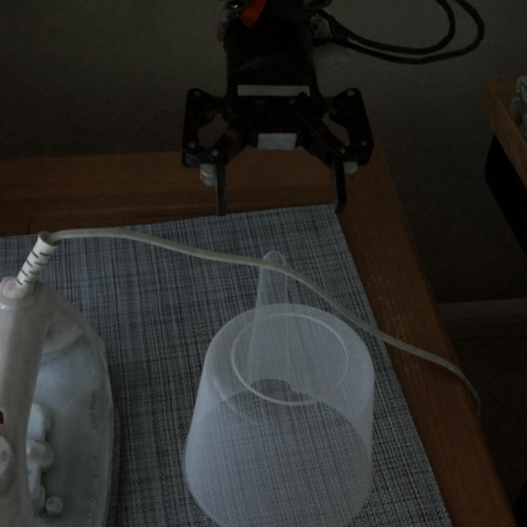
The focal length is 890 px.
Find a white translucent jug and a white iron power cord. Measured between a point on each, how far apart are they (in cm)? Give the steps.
White translucent jug: pixel (306, 471), depth ≈ 53.7 cm
White iron power cord: pixel (423, 353), depth ≈ 66.1 cm
Offset in the image plane ≈ 11.0 cm
Depth offset = 66.1 − 53.7 = 12.4 cm
Distance = √(offset in the image plane² + depth offset²) = √(11.0² + 12.4²) = 16.6 cm
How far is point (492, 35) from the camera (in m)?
1.143
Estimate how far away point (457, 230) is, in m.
1.397
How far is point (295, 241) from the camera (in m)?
0.784
